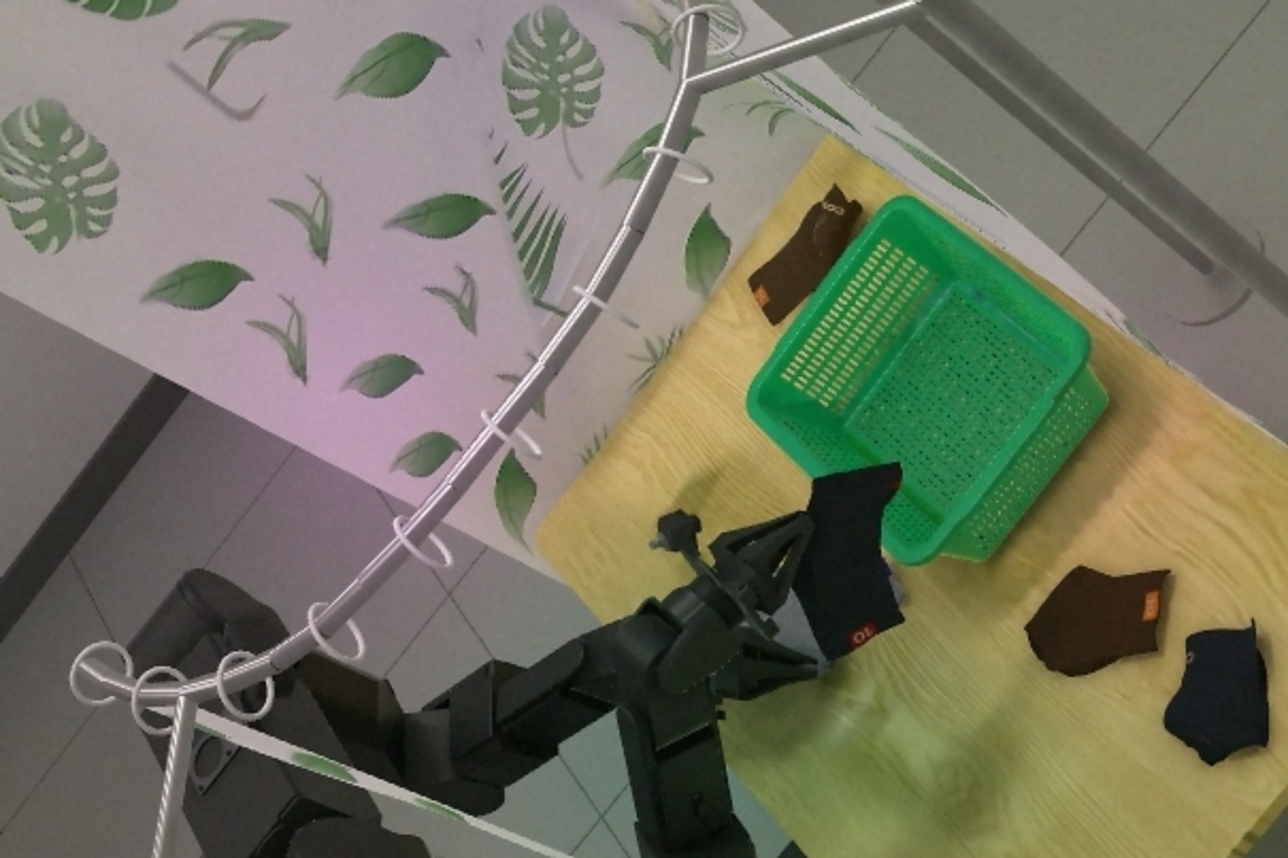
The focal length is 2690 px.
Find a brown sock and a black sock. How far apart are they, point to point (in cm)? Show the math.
Brown sock: at (1078, 629), depth ≈ 248.4 cm
Black sock: at (829, 578), depth ≈ 239.5 cm
Difference in the image plane ≈ 23.5 cm
Depth difference = 248.4 - 239.5 = 8.9 cm
Straight-line distance = sqrt(difference in the image plane^2 + depth difference^2) = sqrt(23.5^2 + 8.9^2) = 25.1 cm
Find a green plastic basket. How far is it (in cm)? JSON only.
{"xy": [916, 535], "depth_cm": 257.4}
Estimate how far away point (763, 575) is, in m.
2.331
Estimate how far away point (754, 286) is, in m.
2.953
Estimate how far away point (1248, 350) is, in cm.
345.7
